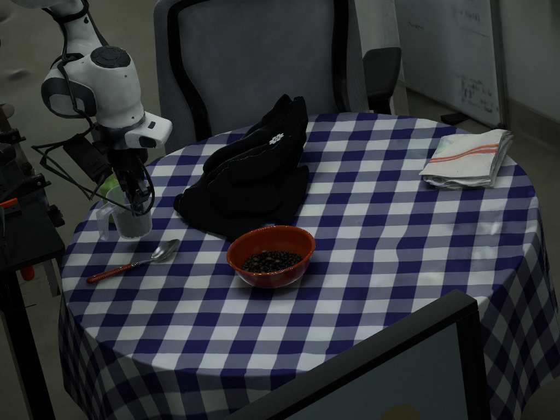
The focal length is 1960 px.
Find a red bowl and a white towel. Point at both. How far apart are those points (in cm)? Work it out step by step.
Red bowl: pixel (242, 250), depth ≈ 362.1 cm
White towel: pixel (472, 161), depth ≈ 376.9 cm
Gap across the image ≈ 47.1 cm
Depth gap = 376.9 − 362.1 = 14.8 cm
Distance = √(gap across the image² + depth gap²) = √(47.1² + 14.8²) = 49.4 cm
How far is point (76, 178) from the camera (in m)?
5.592
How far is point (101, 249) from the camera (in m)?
3.772
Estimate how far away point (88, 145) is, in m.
3.553
